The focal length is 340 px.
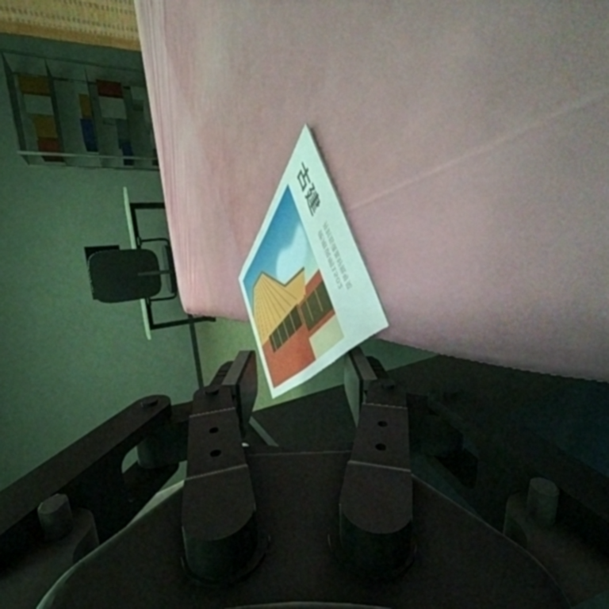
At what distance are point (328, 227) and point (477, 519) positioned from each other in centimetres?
10.4

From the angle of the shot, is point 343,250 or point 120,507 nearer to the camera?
point 120,507

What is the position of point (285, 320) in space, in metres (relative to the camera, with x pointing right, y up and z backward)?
(-0.010, -0.009, -0.189)

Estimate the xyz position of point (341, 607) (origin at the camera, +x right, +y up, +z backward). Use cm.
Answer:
(0.3, -2.4, -2.7)

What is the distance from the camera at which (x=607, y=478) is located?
7.0 cm

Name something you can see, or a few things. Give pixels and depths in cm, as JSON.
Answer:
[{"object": "postcard", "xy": [323, 284], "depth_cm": 14.6}]

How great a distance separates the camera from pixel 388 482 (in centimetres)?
6.1

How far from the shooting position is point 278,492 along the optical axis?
0.230 ft

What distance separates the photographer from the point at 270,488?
0.07 m

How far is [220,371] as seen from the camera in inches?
5.52

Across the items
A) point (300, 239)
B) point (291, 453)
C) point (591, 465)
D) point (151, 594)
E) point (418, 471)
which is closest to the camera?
point (151, 594)

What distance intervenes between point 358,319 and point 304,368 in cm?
6.0

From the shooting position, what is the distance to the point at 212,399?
107mm

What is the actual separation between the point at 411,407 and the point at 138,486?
0.281 ft

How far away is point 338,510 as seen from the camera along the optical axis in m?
0.07

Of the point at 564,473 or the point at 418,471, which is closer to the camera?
the point at 564,473

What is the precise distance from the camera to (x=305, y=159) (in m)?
0.14

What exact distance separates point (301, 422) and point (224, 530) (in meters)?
0.24
